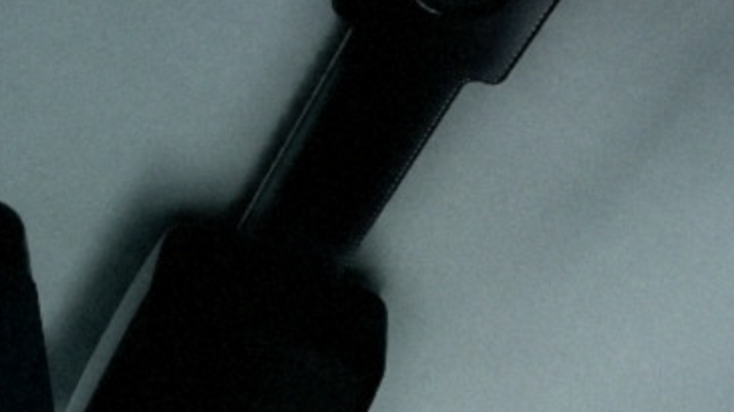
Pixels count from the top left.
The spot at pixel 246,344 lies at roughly 21 cm from the camera.
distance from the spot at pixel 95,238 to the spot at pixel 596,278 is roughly 9 cm
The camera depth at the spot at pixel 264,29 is 19 cm.
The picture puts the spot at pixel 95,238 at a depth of 23 cm.
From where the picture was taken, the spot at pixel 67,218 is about 22 cm away.
